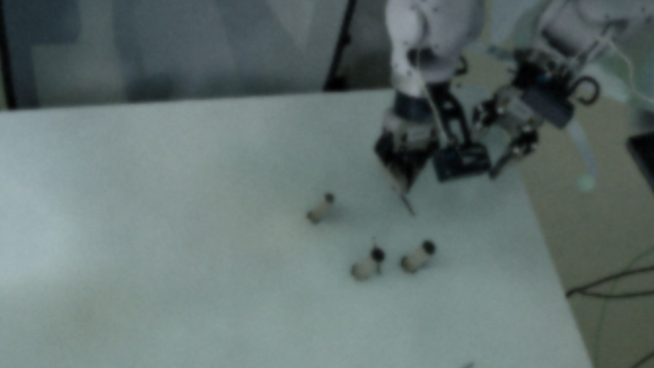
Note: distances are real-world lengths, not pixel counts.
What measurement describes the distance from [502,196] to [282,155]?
34.2 cm

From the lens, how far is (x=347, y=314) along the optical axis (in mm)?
1189

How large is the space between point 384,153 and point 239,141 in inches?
8.03

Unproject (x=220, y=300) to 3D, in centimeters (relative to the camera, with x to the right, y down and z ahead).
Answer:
(-13.3, 14.6, 113.8)

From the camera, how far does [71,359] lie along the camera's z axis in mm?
1044

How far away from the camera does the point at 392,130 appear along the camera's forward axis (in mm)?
1167

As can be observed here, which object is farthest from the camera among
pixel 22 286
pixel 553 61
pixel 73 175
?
pixel 553 61

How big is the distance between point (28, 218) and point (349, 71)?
61.6 cm

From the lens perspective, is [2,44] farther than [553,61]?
No

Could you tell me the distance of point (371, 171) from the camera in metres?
1.30

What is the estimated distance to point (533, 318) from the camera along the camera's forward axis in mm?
1285

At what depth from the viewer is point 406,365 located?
1.19 metres

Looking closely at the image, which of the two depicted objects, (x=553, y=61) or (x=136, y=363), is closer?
(x=136, y=363)

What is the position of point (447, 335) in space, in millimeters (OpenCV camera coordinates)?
(163, 206, 1225)

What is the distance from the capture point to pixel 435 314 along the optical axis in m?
1.23

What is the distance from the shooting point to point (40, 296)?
3.494ft

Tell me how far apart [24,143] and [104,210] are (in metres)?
0.13

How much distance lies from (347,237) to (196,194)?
21.1cm

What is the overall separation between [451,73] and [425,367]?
383 mm

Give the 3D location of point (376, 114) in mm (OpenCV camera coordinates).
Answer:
(74, -101, 1351)

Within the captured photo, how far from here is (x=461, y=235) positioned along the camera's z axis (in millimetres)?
1306

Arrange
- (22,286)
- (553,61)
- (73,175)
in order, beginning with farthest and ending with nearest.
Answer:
(553,61)
(73,175)
(22,286)
